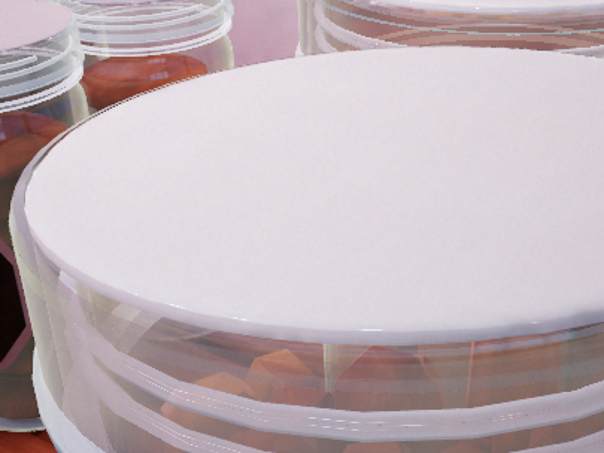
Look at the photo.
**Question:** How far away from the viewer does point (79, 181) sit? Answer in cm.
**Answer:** 6.7 centimeters

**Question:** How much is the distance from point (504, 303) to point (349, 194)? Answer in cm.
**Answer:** 1.7 centimeters

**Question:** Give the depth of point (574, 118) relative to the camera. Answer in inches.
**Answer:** 2.8 inches

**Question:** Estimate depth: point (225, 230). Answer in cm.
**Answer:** 5.8 centimeters

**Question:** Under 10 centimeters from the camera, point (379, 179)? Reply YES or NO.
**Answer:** YES

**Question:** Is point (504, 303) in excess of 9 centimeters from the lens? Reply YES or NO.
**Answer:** NO

